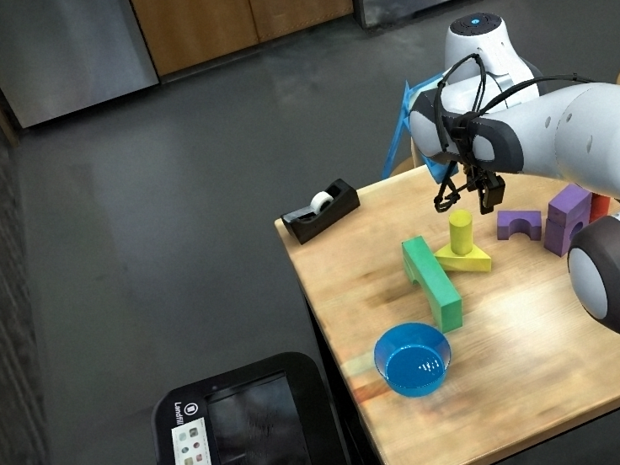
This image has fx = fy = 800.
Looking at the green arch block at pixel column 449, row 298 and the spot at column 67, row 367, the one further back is the spot at column 67, row 367.
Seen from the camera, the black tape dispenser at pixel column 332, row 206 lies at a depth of 1.5 m.
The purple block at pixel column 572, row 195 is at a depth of 1.3 m.
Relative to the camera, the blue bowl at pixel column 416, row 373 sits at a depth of 1.3 m.
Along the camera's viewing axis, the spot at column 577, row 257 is 0.7 m out.
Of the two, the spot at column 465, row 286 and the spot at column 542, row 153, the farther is the spot at column 465, row 286.
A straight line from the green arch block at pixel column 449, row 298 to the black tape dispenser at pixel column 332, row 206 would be 0.3 m long.
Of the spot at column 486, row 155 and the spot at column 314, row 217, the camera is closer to the spot at column 486, row 155.
